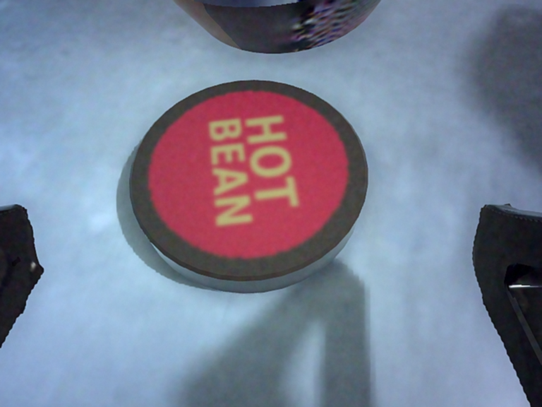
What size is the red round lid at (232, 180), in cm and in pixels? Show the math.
Physical span ≈ 7.0 cm
Opposite edges: (137, 148), (356, 222)
Span in pixels = sqrt((356 - 137)^2 + (222 - 148)^2) = 231 px
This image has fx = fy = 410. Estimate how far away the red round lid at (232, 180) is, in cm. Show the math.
Distance = focal length * physical span / span in pixels = 410 * 7.0 / 231 = 12.4 cm
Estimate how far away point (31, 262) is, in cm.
8.4
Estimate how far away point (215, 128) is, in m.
0.131
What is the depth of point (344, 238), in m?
0.113
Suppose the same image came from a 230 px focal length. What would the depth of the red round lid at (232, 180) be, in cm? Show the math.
Distance = focal length * physical span / span in pixels = 230 * 7.0 / 231 = 7.0 cm
